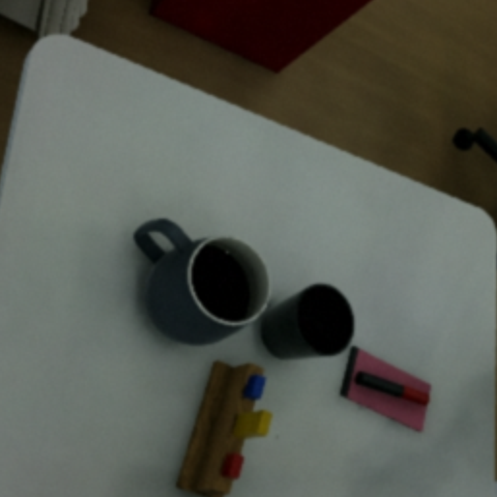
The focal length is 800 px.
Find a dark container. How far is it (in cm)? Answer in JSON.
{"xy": [289, 335], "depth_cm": 74.0}
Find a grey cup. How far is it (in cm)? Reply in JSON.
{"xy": [176, 302], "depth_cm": 66.4}
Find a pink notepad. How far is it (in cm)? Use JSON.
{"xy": [356, 393], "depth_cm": 83.8}
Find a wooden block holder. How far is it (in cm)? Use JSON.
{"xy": [231, 424], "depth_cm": 69.7}
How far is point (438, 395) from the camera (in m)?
0.916
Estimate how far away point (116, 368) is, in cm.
69.0
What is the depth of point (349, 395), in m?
0.831
